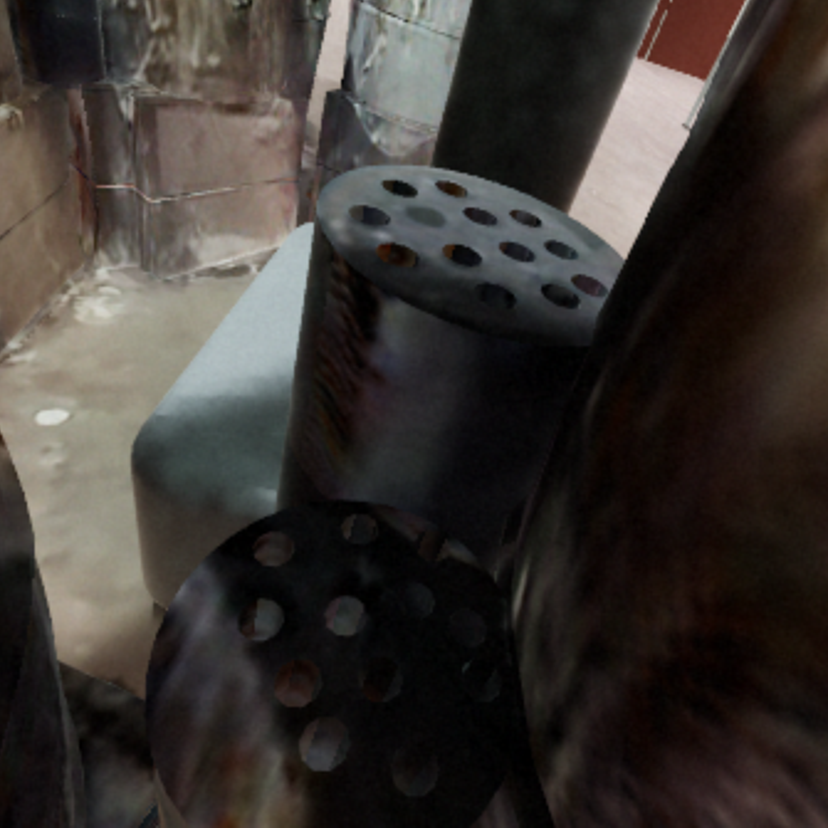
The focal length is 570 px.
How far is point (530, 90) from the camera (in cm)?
40.3
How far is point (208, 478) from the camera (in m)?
0.456
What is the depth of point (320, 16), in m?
1.352
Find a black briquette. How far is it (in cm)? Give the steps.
Location: (265, 703)
Opposite edges: (148, 663), (511, 663)
Span in pixels = 511 − 148 = 363 px
True span ≈ 9.1 cm
Distance = focal length × true span ÷ span in pixels = 570 × 9.1 ÷ 363 = 14.3 cm
